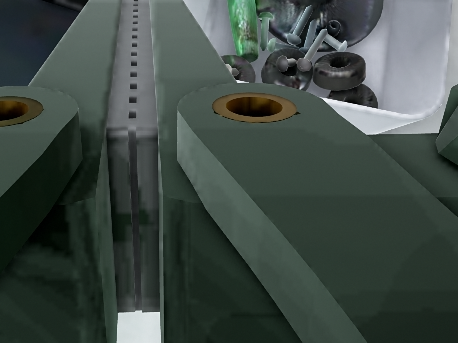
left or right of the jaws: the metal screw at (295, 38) right
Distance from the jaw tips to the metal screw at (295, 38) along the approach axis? 10.6 cm
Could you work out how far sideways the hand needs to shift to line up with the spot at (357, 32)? 8.3 cm to the right
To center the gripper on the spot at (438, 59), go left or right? right
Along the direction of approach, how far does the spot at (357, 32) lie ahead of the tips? 11.3 cm
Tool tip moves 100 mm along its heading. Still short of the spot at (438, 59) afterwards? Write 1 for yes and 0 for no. 0
